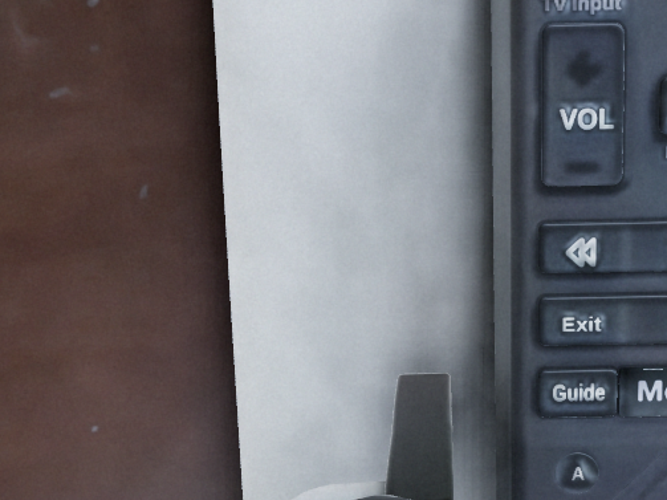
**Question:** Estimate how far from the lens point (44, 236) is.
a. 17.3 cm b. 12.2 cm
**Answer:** a

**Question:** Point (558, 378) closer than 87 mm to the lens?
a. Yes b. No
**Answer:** b

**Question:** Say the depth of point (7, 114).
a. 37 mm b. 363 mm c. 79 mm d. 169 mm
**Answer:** d

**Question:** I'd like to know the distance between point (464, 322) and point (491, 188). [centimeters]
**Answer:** 1.9 cm.

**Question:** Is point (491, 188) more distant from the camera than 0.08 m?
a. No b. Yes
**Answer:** b

